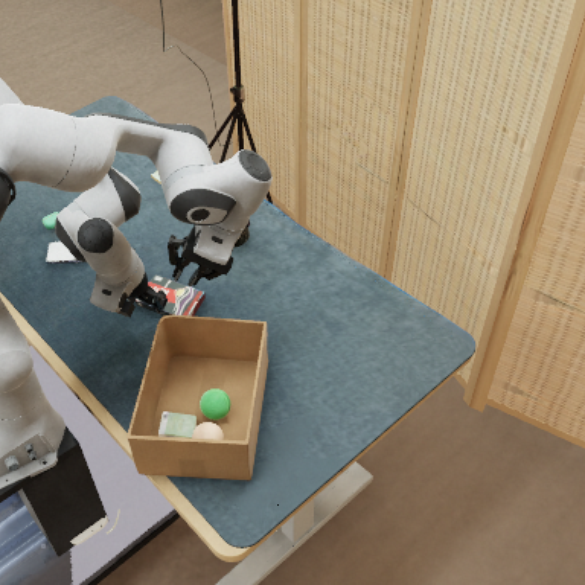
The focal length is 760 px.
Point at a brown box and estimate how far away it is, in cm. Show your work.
Location: (189, 363)
Edges: (186, 476), (209, 317)
Apparent span = √((209 - 186)² + (476 - 317)²) = 161 px
Actual span ≈ 32.7 cm
Distance = focal length × actual span / apparent span = 760 × 32.7 / 161 = 154.4 cm
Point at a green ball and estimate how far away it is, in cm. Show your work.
Location: (217, 402)
Edges: (204, 393), (226, 415)
Apparent span = √((226 - 204)² + (415 - 393)²) = 31 px
Actual span ≈ 6.4 cm
Distance = focal length × actual span / apparent span = 760 × 6.4 / 31 = 156.9 cm
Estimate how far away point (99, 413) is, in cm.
160.1
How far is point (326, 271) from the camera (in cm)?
182.0
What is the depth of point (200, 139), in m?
1.302
